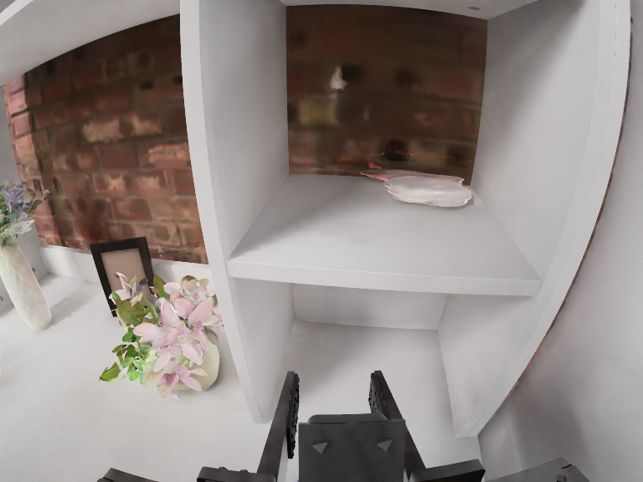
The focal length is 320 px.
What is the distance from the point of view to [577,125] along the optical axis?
16.0 cm

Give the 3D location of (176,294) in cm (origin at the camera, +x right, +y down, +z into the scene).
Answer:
(-16.8, 6.2, 33.6)

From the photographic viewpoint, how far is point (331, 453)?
0.067m

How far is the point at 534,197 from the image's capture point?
0.228 meters

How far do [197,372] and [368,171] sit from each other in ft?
1.057

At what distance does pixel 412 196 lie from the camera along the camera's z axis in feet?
1.076

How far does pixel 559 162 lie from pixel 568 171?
0.048 ft

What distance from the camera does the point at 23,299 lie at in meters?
0.411

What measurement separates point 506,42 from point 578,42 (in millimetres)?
137

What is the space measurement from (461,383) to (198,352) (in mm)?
330

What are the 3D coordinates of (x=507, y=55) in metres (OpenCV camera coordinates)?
(0.197, -0.196, 0.254)

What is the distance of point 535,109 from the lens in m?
0.217

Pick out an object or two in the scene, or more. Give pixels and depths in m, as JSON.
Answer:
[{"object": "tall white vase", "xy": [40, 315], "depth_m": 0.448}, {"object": "white lumpy disc", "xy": [394, 182], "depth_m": 0.363}]

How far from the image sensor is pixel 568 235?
0.185 metres

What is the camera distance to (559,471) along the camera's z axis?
0.066 metres

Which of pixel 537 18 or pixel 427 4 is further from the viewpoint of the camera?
pixel 427 4

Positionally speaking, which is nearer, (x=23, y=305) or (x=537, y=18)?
(x=537, y=18)

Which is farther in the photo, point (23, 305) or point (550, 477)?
point (23, 305)
